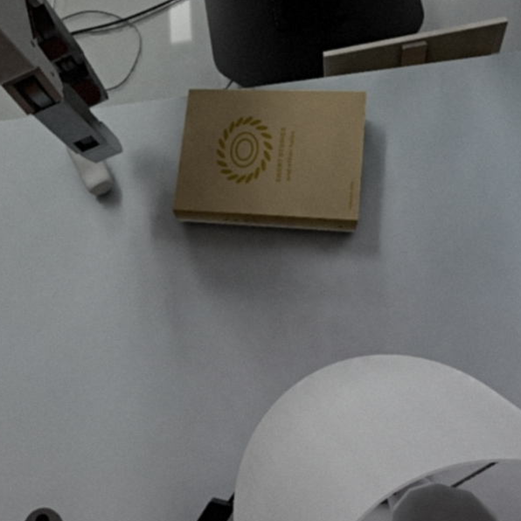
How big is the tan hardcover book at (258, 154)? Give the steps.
Physical span ≈ 21.2 cm
Edge pixels: (181, 150), (361, 161)
Apparent span = √((361 − 181)² + (161 − 150)²) = 180 px
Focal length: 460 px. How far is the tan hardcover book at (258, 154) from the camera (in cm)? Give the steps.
Depth = focal length × physical span ÷ apparent span = 460 × 21.2 ÷ 180 = 54.2 cm
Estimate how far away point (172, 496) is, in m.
0.521
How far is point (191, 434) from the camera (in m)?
0.531
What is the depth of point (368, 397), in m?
0.243
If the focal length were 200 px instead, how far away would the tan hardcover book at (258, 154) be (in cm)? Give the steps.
Depth = focal length × physical span ÷ apparent span = 200 × 21.2 ÷ 180 = 23.6 cm
